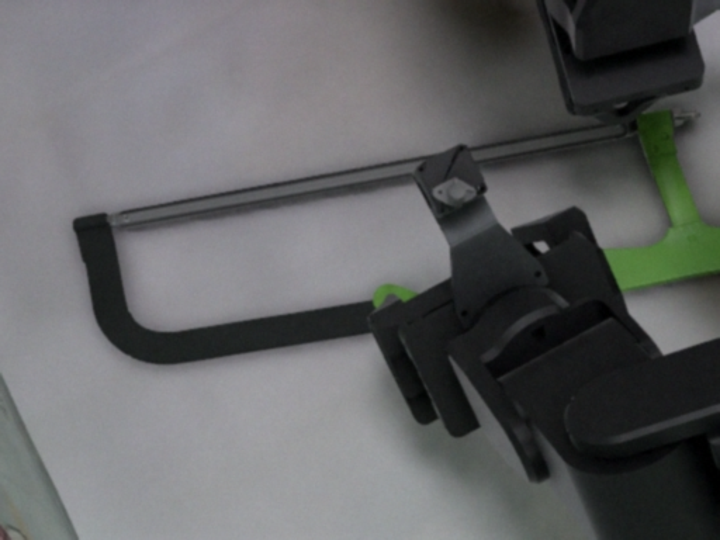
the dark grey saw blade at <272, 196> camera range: 88.7 centimetres.
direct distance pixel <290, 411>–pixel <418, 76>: 21.8 centimetres.
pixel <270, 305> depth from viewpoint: 87.4 centimetres.
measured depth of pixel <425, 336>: 71.9 centimetres.
